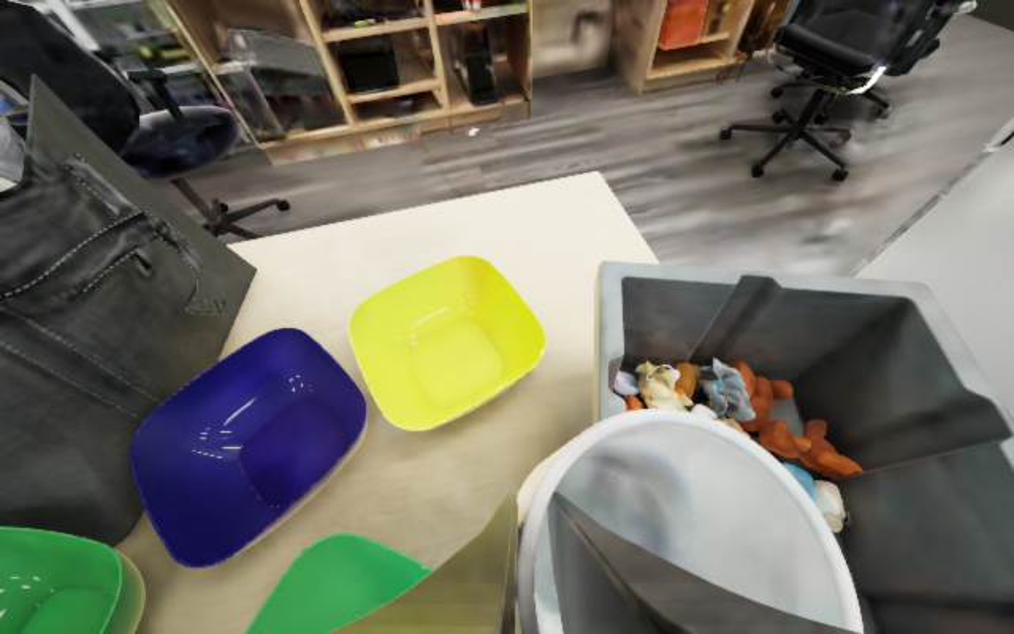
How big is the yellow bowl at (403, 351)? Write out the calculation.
Real span ≈ 20.3 cm
Opposite edges: (364, 380), (525, 300)
Apparent span = sqrt((525 - 364)^2 + (380 - 300)^2) = 180 px
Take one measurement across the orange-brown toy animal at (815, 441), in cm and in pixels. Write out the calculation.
Real span ≈ 4.5 cm
Opposite edges: (805, 464), (825, 421)
Apparent span = sqrt((825 - 805)^2 + (464 - 421)^2) = 47 px
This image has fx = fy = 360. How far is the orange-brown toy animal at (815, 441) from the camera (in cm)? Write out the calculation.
Depth = focal length * real span / apparent span = 360 * 4.5 / 47 = 34.5 cm
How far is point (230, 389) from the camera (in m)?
0.419
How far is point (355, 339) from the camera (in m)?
0.420
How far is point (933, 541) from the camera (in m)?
0.263
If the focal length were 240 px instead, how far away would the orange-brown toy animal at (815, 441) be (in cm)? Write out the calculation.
Depth = focal length * real span / apparent span = 240 * 4.5 / 47 = 23.0 cm
